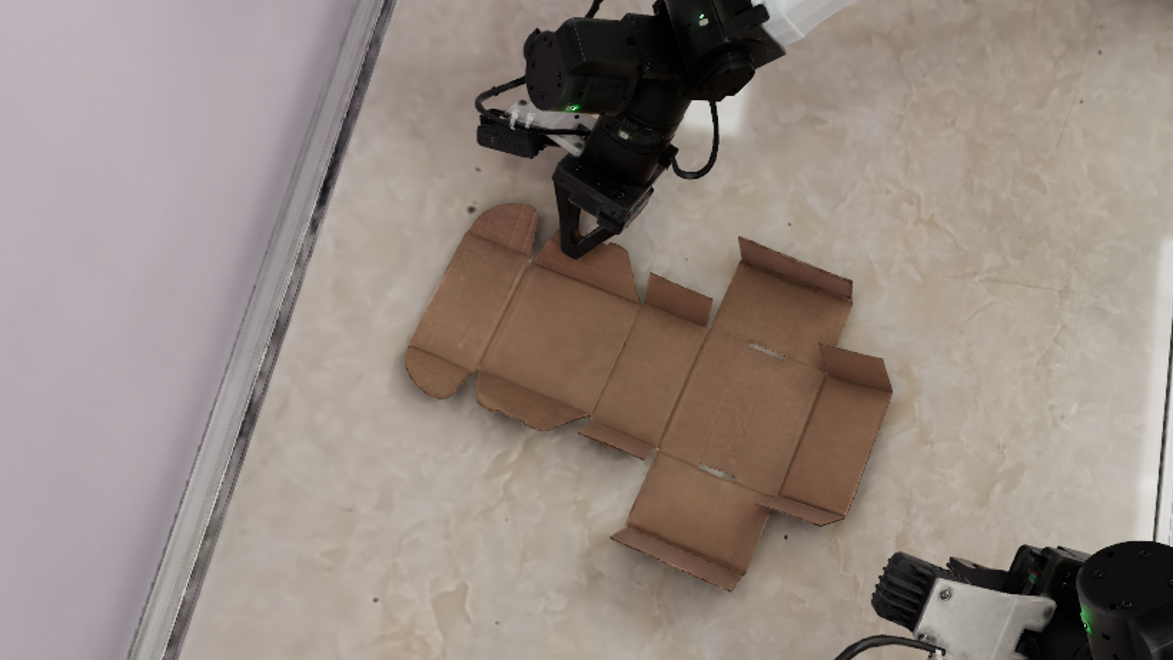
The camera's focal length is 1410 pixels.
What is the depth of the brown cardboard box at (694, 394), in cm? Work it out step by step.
True size: about 37.4 cm
Edge pixels: (440, 282), (865, 469)
Size in pixels = sqrt((865 - 440)^2 + (469 - 282)^2) = 464 px
Depth = focal length * true size / size in pixels = 1410 * 37.4 / 464 = 113.7 cm
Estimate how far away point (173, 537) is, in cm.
110.8
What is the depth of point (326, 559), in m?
1.081
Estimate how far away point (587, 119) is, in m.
1.104
